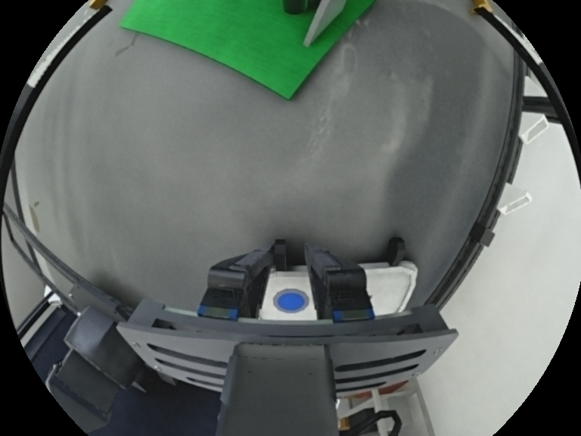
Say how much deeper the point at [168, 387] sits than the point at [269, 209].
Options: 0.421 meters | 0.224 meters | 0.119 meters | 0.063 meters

0.119 meters

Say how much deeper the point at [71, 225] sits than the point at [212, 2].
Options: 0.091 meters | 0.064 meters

0.091 meters

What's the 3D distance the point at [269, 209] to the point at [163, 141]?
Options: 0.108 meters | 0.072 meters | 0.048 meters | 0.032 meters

0.108 meters

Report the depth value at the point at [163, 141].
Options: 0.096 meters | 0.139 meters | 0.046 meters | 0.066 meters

0.139 meters

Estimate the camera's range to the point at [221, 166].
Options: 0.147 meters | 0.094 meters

0.147 meters

